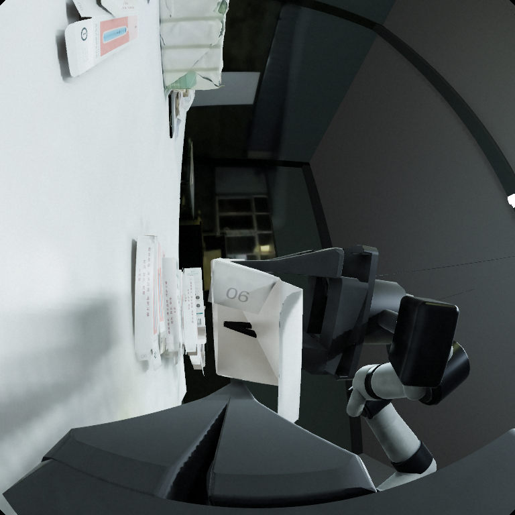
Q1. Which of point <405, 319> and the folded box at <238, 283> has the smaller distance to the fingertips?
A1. From the fingertips, the nearer of point <405, 319> and the folded box at <238, 283> is the folded box at <238, 283>.

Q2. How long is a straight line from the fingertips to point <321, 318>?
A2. The separation between the fingertips and point <321, 318> measures 5.1 inches.

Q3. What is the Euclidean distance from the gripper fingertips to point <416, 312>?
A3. The separation between the fingertips and point <416, 312> measures 3.4 inches.

